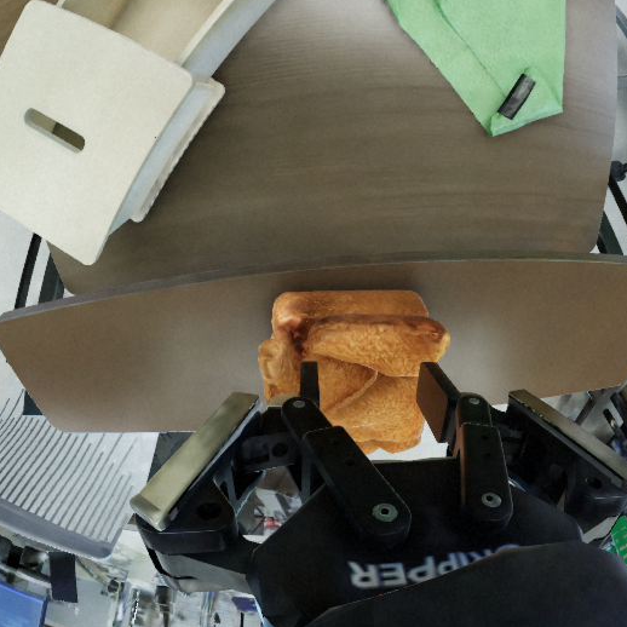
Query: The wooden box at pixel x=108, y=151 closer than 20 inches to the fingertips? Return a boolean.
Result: true
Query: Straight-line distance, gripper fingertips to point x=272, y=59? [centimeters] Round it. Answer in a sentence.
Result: Point x=272, y=59 sits 27 centimeters from the gripper's fingertips.
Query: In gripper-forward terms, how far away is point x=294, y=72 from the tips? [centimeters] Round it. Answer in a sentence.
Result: Depth-wise, along the approach, point x=294, y=72 lies in front of the fingers by 16 centimeters.
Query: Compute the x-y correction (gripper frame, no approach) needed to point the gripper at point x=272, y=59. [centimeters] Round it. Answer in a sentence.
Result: To line the gripper up with point x=272, y=59 in its own frame, it should move 6 centimeters left and 21 centimeters up.
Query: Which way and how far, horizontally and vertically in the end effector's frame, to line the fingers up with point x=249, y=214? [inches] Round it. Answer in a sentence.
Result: The in-plane displacement from the gripper axis to point x=249, y=214 amounts to 3 inches left and 3 inches up.
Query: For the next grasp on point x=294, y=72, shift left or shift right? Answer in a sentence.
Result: To line up with point x=294, y=72, the gripper must shift left.
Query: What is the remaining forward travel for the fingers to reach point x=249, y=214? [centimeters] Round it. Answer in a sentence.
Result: The forward distance from the fingertips along the approach axis to point x=249, y=214 is 19 centimeters.
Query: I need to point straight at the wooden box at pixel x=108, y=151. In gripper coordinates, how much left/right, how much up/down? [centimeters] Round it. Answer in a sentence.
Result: The in-plane displacement from the gripper axis to the wooden box at pixel x=108, y=151 amounts to 15 centimeters left and 12 centimeters up.
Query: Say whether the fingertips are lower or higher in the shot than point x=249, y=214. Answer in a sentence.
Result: The fingertips are lower in the shot.
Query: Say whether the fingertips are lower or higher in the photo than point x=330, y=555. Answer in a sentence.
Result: In the photo, the fingertips appear higher than point x=330, y=555.
